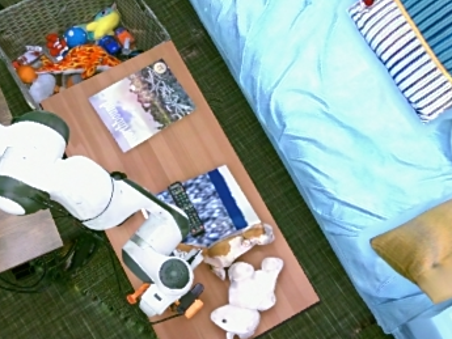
Query: Quick one: depth of the white plush unicorn located at (245, 300)? (Unit: m) Return JSON.
Result: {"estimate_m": 1.93}
Query: Any idea how wide the magazine located at (125, 101) is? (Unit: m) Return JSON.
Result: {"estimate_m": 0.25}
Query: What's the camera depth reading for the magazine located at (125, 101)? (Unit: m) Return JSON.
Result: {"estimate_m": 2.15}
